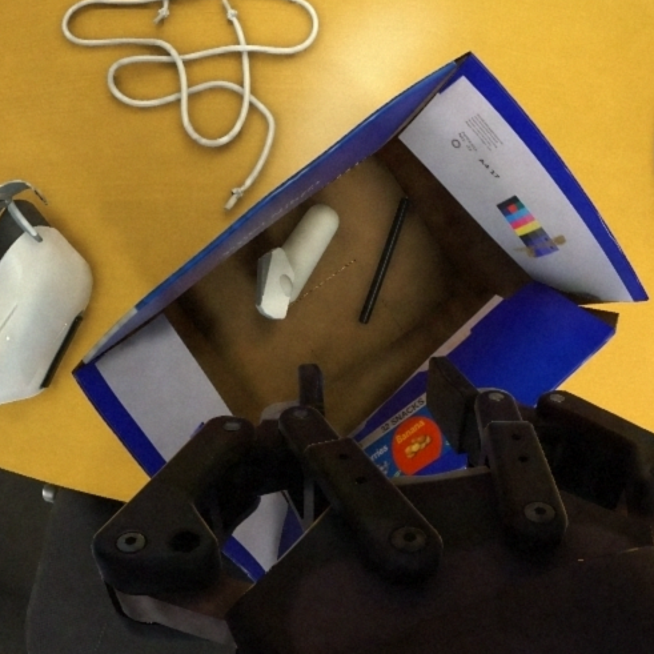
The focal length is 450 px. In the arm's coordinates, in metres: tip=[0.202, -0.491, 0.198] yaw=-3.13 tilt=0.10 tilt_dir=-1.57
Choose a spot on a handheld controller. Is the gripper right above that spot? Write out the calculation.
Handheld controller: pixel (313, 232)
Going straight down, the gripper lands at: (322, 293)
Error right in the picture ≈ -0.008 m
Error up in the picture ≈ 0.058 m
Picture right, in the arm's axes = (cos(yaw), sin(yaw)) = (cos(-3.13), sin(-3.13)) = (-1.000, -0.012)
Picture up, in the arm's axes = (-sin(yaw), cos(yaw)) = (0.012, -1.000)
Move = error right × picture right + error up × picture up = -0.008 × (-1.000, -0.012) + 0.058 × (0.012, -1.000) = (0.009, -0.058) m
New position = tip + move = (0.202, -0.491) + (0.009, -0.058) = (0.211, -0.549) m
Distance to move = √(0.009² + (-0.058)²) = 0.059 m
Lined up (within 0.02 m)? 0.059 ≥ 0.02, so no
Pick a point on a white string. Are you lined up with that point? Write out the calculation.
White string: pixel (111, 84)
Going straight down, the gripper lands at: (322, 293)
Error right in the picture ≈ -0.195 m
Error up in the picture ≈ 0.211 m
Picture right, in the arm's axes = (cos(yaw), sin(yaw)) = (cos(-3.13), sin(-3.13)) = (-1.000, -0.012)
Picture up, in the arm's axes = (-sin(yaw), cos(yaw)) = (0.012, -1.000)
Move = error right × picture right + error up × picture up = -0.195 × (-1.000, -0.012) + 0.211 × (0.012, -1.000) = (0.198, -0.209) m
New position = tip + move = (0.202, -0.491) + (0.198, -0.209) = (0.400, -0.700) m
Distance to move = √(0.198² + (-0.209)²) = 0.288 m
Lined up (within 0.02 m)? 0.288 ≥ 0.02, so no
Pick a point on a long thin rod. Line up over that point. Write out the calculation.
Long thin rod: pixel (385, 263)
Going straight down, the gripper lands at: (322, 293)
Error right in the picture ≈ 0.058 m
Error up in the picture ≈ 0.028 m
Picture right, in the arm's axes = (cos(yaw), sin(yaw)) = (cos(-3.13), sin(-3.13)) = (-1.000, -0.012)
Picture up, in the arm's axes = (-sin(yaw), cos(yaw)) = (0.012, -1.000)
Move = error right × picture right + error up × picture up = 0.058 × (-1.000, -0.012) + 0.028 × (0.012, -1.000) = (-0.058, -0.029) m
New position = tip + move = (0.202, -0.491) + (-0.058, -0.029) = (0.144, -0.520) m
Distance to move = √((-0.058)² + (-0.029)²) = 0.065 m
Lined up before the move (within 0.02 m)? 0.065 ≥ 0.02, so no
